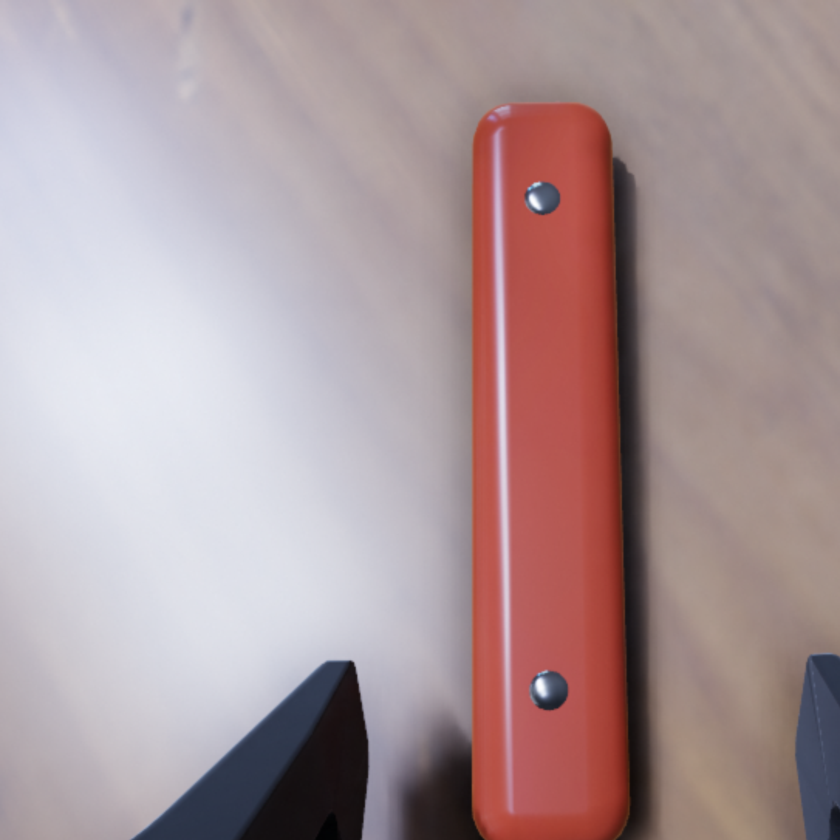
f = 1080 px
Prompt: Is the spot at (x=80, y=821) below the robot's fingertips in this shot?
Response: yes

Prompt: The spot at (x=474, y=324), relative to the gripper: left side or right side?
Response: left

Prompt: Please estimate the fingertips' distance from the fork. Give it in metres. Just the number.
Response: 0.015

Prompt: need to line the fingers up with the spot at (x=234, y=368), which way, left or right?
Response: left

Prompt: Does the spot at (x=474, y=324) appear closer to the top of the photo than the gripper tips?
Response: yes

